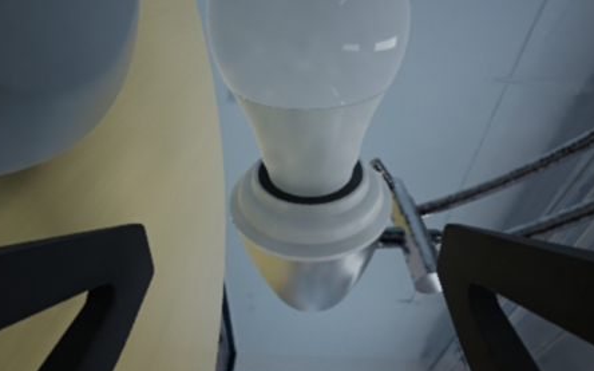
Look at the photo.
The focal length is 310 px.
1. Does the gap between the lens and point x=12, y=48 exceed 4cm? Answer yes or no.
Yes.
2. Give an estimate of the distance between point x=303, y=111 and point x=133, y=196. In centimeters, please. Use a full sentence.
The distance from point x=303, y=111 to point x=133, y=196 is 14.2cm.
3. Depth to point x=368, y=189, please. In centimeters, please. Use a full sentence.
The camera's distance to point x=368, y=189 comes out to 10.1cm.
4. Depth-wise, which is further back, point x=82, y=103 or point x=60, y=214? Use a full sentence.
Of point x=82, y=103 and point x=60, y=214, the more remote from the camera is point x=60, y=214.
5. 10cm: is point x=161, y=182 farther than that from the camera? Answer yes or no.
Yes.
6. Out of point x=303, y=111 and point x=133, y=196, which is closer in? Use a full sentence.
Comparing point x=303, y=111 and point x=133, y=196, the smaller distance from the camera belongs to point x=303, y=111.
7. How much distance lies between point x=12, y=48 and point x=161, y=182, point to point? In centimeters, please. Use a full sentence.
Between point x=12, y=48 and point x=161, y=182, the distance is 14.6cm.
